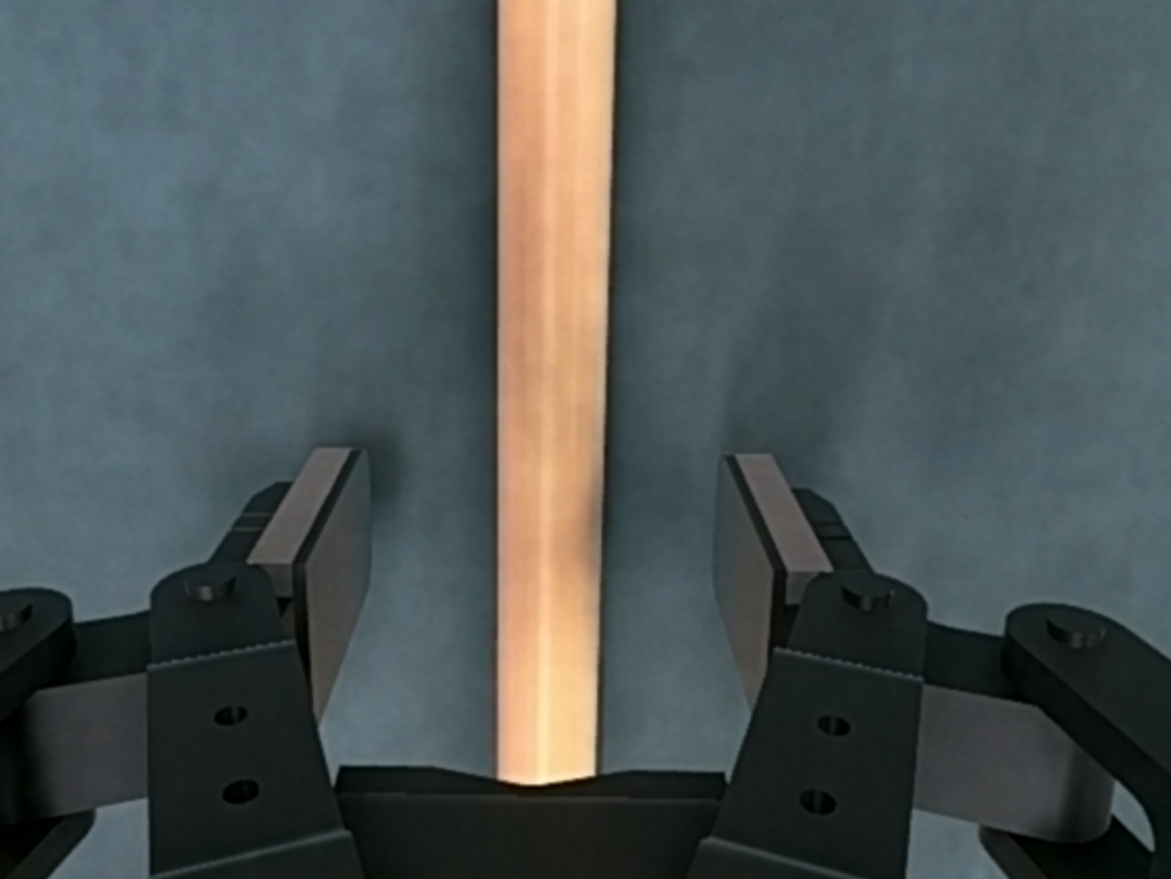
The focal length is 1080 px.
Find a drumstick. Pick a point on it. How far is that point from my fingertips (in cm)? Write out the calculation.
Where the fingertips would meet: at (541, 525), depth ≈ 15.2 cm
Drumstick: at (556, 70), depth ≈ 13.4 cm
Forward = object depth - fingertip depth = 13.4 - 15.2 = -1.8 cm
Right of the fingertips ≈ 0.2 cm
Down from the fingertips ≈ -6.0 cm
Distance = √(forward² + right² + down²) = √((-1.8)² + 0.2² + (-6.0)²) = 6.3 cm
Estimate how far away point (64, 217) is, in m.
0.156
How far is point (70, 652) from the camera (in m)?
0.105
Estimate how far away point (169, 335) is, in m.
0.160
